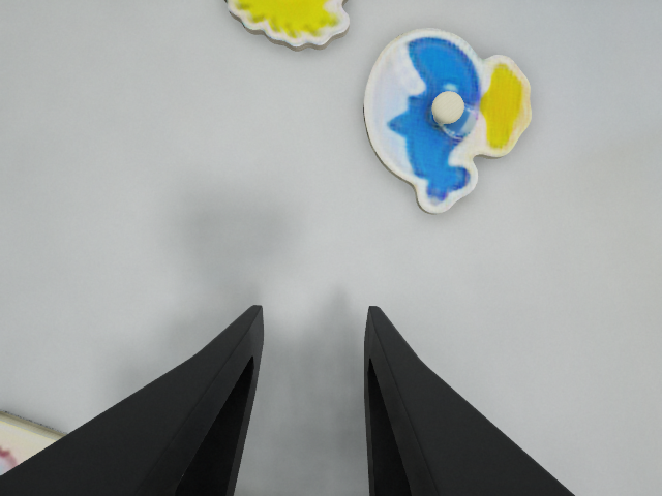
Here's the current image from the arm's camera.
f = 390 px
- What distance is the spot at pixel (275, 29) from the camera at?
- 16.0 centimetres
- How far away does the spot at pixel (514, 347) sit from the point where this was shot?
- 15.7 centimetres
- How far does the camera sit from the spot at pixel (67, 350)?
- 15.9 centimetres
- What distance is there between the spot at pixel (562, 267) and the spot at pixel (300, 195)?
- 11.0 centimetres
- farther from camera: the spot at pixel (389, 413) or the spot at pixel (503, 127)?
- the spot at pixel (503, 127)
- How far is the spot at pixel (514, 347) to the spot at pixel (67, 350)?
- 18.1 centimetres
